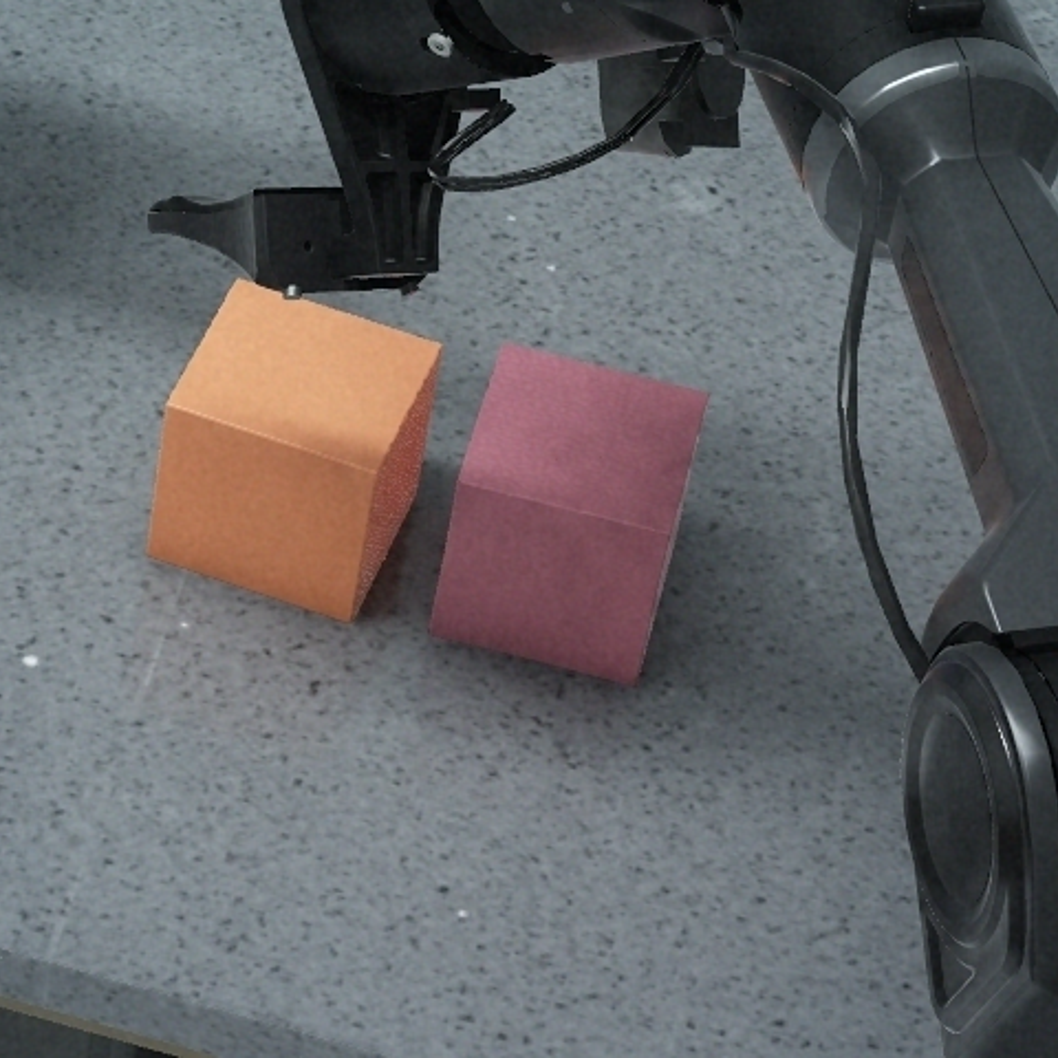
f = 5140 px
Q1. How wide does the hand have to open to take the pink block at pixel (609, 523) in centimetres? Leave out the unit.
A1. 6

